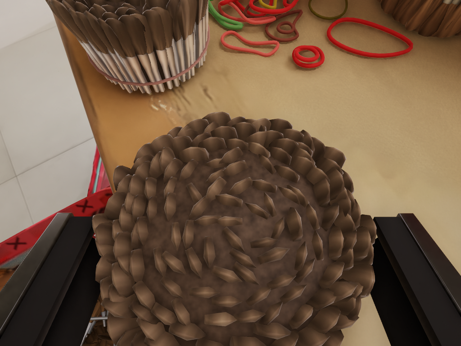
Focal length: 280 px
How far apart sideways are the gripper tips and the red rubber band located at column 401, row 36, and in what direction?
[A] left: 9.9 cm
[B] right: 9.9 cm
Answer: [B]
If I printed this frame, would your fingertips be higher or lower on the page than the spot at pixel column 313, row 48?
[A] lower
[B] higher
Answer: [A]
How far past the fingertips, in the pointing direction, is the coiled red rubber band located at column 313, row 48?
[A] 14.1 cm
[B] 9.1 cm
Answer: [B]
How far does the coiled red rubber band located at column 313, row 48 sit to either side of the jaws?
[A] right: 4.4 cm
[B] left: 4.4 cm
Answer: [A]
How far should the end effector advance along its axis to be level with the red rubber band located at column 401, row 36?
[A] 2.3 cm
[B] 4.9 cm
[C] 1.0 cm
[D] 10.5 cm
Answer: [D]
